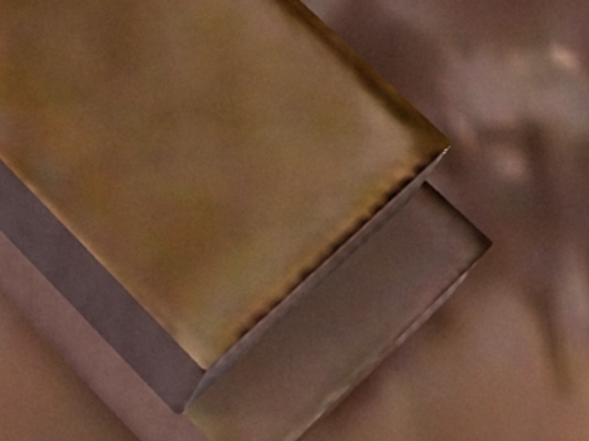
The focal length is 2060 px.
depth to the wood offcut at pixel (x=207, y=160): 29.4 cm
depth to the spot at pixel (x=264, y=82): 30.1 cm
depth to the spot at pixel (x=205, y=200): 29.1 cm
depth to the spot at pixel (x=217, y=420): 29.9 cm
